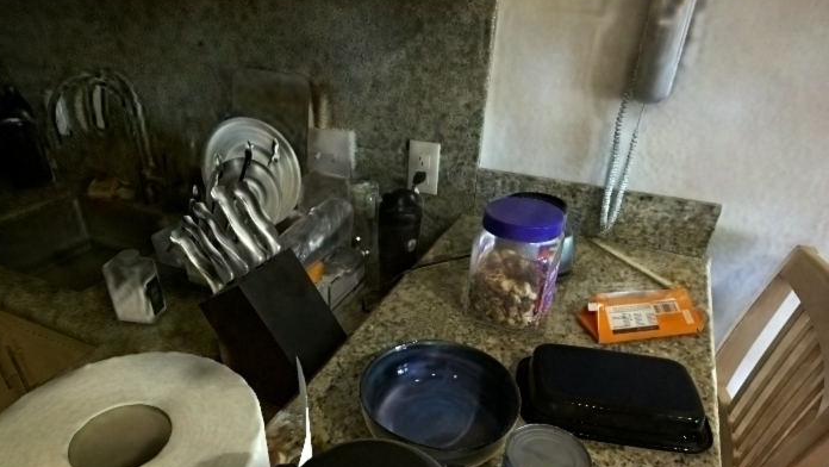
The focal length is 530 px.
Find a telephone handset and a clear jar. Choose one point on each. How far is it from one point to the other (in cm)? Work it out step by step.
Telephone handset: pixel (667, 49), depth ~ 84.5 cm
Clear jar: pixel (518, 296), depth ~ 77.0 cm
Difference across the image ~ 47.3 cm
Depth difference = 84.5 - 77.0 = 7.5 cm
Straight-line distance = sqrt(difference across the image**2 + depth difference**2) = sqrt(47.3**2 + 7.5**2) = 47.9 cm
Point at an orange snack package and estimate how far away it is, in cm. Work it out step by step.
Position in the image: (641, 319)
Edges: (574, 320), (701, 310)
Span in pixels = sqrt((701 - 574)**2 + (320 - 310)**2) = 127 px
Real span ~ 19.4 cm
Distance = focal length * real span / span in pixels = 530 * 19.4 / 127 = 81.0 cm
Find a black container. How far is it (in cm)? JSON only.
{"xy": [621, 409], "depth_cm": 61.7}
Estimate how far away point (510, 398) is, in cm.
61.7
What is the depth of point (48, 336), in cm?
118.9
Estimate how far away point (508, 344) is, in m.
0.787
